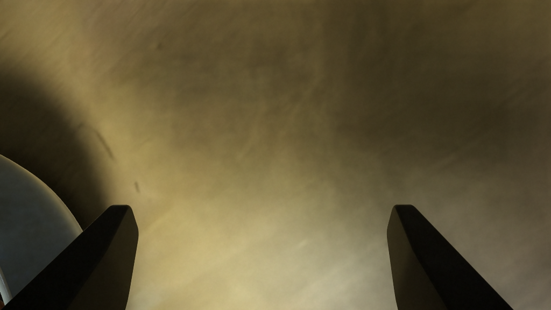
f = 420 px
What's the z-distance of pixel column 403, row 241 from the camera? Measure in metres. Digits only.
0.085
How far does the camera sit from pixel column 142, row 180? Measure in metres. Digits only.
0.203
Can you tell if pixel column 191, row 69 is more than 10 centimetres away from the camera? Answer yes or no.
Yes
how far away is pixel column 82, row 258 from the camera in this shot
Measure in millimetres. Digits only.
77
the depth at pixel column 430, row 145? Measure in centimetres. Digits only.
16.4
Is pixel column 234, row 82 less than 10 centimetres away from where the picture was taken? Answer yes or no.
No
